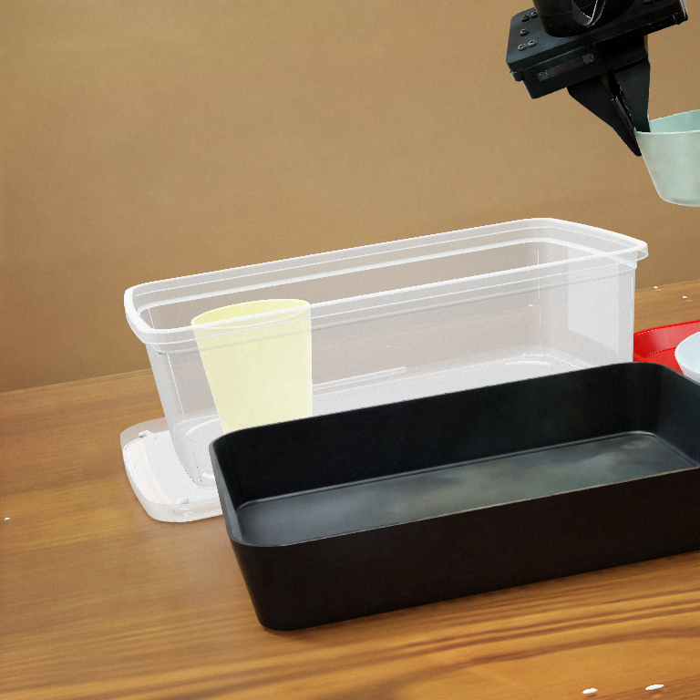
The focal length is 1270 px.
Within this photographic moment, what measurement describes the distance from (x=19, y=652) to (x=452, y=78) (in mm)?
676

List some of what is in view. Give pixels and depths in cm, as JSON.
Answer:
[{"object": "black tray", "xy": [363, 516], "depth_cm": 68.4}]

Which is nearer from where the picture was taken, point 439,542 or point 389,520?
point 439,542

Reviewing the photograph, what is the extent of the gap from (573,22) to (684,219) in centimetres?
47.3

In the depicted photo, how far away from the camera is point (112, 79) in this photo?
1053 millimetres

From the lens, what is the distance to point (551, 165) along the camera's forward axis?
3.687ft

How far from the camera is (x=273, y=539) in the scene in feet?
2.194

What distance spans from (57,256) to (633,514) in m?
0.645

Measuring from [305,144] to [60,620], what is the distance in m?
0.574

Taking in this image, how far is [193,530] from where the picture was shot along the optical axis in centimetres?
70.9

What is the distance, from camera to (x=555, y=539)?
0.572 m

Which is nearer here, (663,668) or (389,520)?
(663,668)

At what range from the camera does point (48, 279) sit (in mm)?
1080

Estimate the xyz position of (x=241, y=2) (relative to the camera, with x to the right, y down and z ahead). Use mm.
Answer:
(-90, -289, 1055)

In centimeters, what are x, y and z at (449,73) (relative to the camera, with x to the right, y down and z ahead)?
(8.6, -23.8, 109.3)

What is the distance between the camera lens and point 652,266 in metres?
1.157

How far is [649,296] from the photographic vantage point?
1.124 meters

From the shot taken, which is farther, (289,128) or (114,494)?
(289,128)
